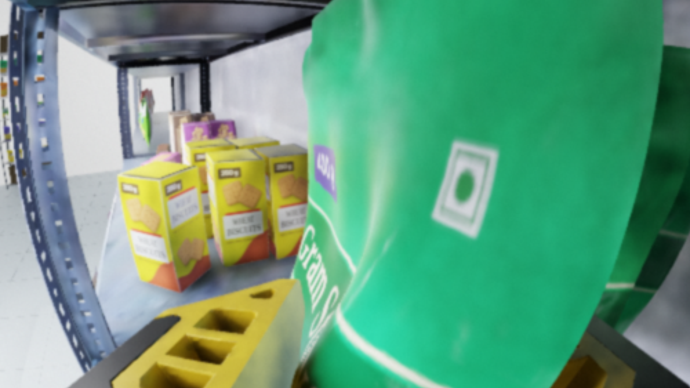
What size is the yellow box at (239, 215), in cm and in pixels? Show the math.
True size ≈ 17.8 cm
Edge pixels: (234, 150), (243, 263)
Apparent size = sqrt((243 - 234)^2 + (263 - 150)^2) = 113 px
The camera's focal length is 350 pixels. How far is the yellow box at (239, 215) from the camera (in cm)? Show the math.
Depth = focal length * true size / apparent size = 350 * 17.8 / 113 = 55.1 cm
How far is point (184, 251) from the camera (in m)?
0.429
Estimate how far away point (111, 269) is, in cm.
44.7
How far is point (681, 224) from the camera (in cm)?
12.5
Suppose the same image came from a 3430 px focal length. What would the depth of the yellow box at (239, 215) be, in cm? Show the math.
Depth = focal length * true size / apparent size = 3430 * 17.8 / 113 = 540.3 cm
